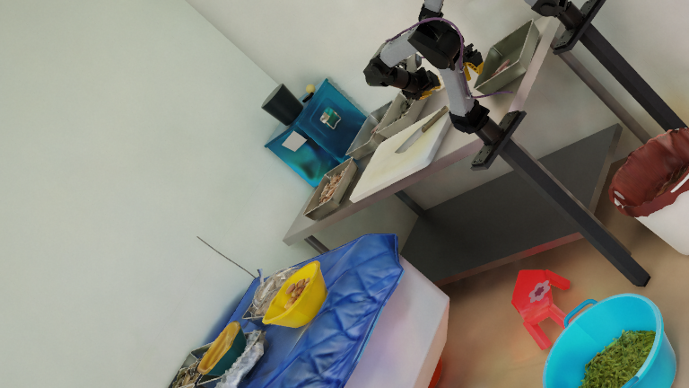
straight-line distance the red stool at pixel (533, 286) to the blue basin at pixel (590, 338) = 0.41 m
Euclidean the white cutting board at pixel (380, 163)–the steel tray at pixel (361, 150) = 0.29 m
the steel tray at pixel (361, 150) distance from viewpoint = 3.40 m
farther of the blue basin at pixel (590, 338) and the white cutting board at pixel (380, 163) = the white cutting board
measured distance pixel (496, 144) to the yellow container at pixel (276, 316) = 0.83 m
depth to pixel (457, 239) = 3.46 m
